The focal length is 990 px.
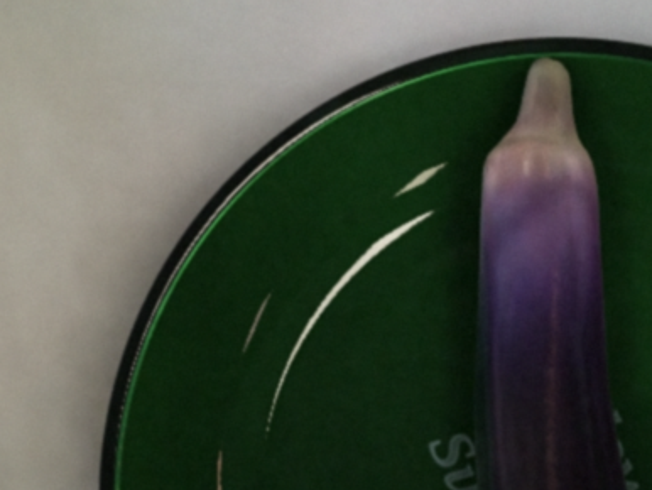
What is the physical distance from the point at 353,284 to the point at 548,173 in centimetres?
6.5

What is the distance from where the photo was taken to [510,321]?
9.24 inches

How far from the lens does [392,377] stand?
27.0 centimetres

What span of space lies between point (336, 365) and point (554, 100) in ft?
0.302

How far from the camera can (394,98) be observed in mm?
257

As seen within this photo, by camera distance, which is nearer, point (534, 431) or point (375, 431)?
point (534, 431)

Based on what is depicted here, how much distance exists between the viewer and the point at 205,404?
0.265 metres

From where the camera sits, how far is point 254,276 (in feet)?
0.879

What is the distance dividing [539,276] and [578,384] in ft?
0.091

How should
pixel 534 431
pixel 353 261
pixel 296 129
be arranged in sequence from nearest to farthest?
pixel 534 431 < pixel 296 129 < pixel 353 261

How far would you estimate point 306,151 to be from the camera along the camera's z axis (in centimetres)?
25.8

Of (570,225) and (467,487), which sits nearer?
(570,225)

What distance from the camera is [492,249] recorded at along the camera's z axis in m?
0.242

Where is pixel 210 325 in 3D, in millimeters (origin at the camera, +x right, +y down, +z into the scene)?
(-30, 21, 263)

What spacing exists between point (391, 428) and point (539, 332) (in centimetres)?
5.6

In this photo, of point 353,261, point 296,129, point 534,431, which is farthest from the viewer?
point 353,261

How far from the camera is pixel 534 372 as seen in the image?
0.230 metres

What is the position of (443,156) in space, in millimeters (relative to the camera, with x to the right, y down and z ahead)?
(32, -24, 272)

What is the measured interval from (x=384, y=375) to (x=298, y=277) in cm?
3.6

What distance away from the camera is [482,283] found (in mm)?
249

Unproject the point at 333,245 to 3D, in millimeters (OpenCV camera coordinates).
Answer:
(2, 0, 275)

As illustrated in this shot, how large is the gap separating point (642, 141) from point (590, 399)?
0.245 feet
